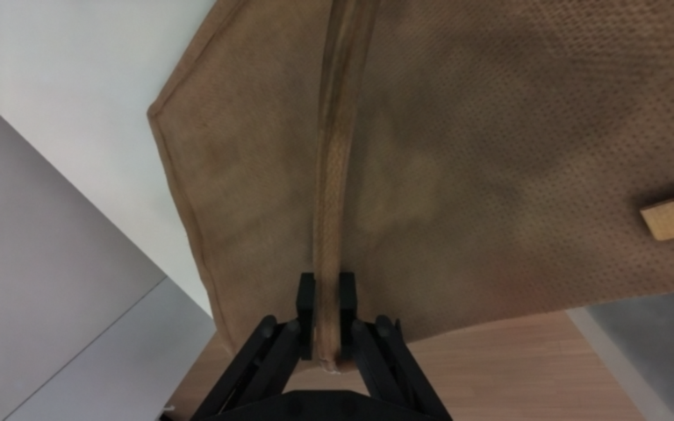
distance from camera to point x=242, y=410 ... 7 centimetres
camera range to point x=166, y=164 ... 20 centimetres
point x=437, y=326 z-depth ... 12 centimetres
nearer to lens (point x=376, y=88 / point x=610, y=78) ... Point x=610, y=78
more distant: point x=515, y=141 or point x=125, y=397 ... Point x=125, y=397
